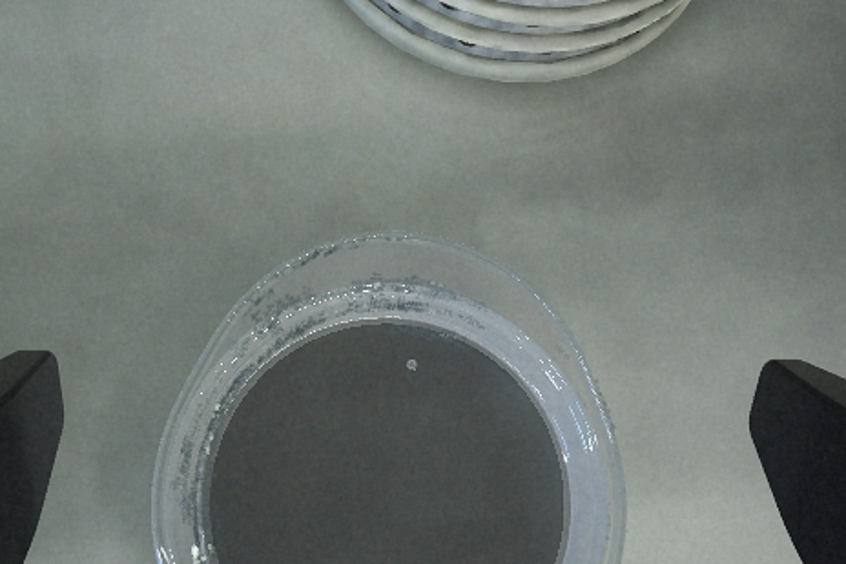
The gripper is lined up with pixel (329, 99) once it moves 11 mm left and 15 mm up.
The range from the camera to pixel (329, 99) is 186 mm.
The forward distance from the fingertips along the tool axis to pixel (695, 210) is 75 mm.
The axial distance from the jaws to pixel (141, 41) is 97 mm.
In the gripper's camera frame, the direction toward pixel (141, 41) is up.
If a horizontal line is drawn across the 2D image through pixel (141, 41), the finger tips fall below it.
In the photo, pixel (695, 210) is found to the right of the gripper.
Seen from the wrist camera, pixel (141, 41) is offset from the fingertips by 49 mm left.
